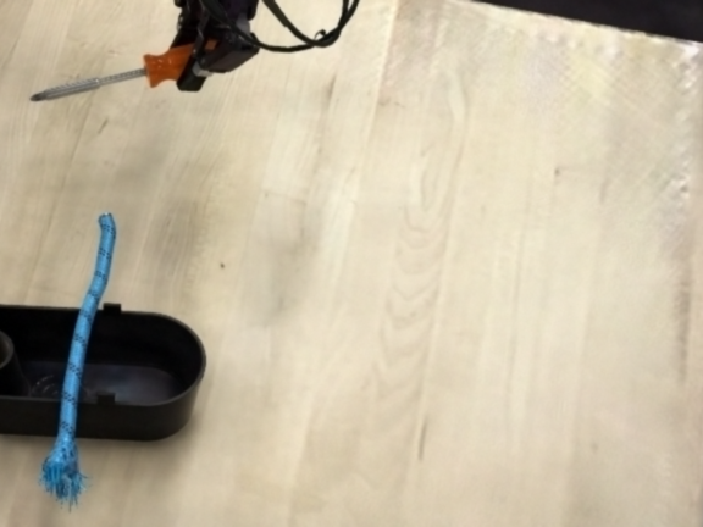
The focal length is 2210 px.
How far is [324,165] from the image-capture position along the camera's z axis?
200.0 centimetres

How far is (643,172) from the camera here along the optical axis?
2.04 m

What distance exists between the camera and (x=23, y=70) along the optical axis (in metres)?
2.04

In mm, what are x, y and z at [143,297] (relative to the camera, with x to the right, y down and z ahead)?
(-177, 28, 1876)

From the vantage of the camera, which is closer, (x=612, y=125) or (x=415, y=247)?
(x=415, y=247)

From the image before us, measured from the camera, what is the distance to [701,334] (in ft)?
6.28

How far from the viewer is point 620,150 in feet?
6.73

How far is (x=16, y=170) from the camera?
195.6cm

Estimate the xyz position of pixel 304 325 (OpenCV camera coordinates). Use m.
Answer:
(-0.040, 0.052, 1.875)

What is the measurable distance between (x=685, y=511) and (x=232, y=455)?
0.37 metres

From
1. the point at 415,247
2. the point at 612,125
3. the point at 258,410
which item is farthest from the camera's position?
the point at 612,125

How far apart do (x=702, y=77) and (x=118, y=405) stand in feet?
2.35

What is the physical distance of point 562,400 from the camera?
1.85m

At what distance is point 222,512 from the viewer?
1740mm

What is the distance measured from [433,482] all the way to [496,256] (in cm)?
25.5

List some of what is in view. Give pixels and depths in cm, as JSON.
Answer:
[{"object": "blue rope", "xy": [59, 467], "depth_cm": 167.2}, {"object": "orange screwdriver", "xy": [162, 62], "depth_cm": 193.4}]

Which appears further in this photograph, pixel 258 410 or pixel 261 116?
pixel 261 116

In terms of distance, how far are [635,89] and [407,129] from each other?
0.23 m
